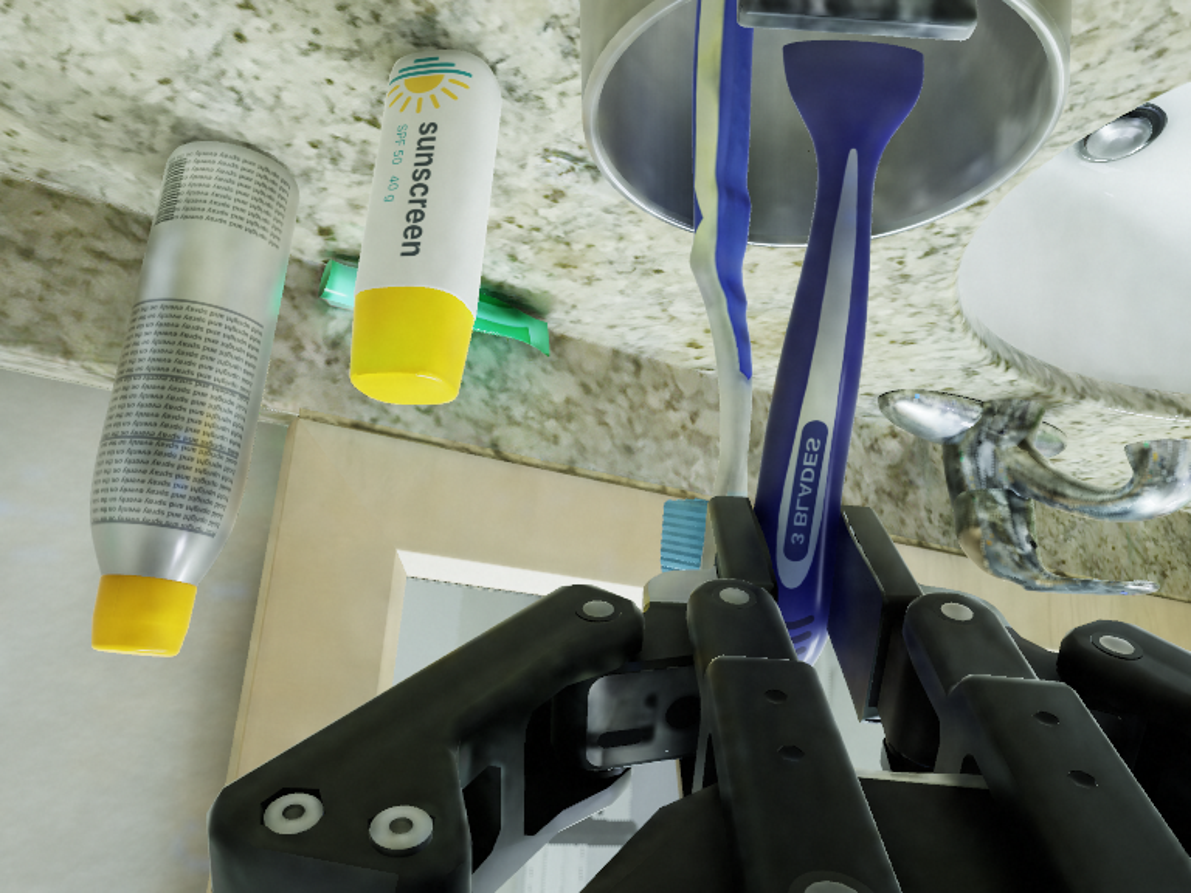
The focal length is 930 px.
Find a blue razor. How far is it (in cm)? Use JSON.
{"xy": [799, 442], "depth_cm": 15.2}
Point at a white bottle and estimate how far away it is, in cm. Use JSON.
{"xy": [433, 182], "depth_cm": 28.6}
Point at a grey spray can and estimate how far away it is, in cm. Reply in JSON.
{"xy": [205, 290], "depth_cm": 34.3}
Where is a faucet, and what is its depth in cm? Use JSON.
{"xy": [1002, 535], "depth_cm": 55.6}
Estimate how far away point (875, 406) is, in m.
0.60
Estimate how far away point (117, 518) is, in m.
0.32
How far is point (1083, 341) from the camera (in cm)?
59.6
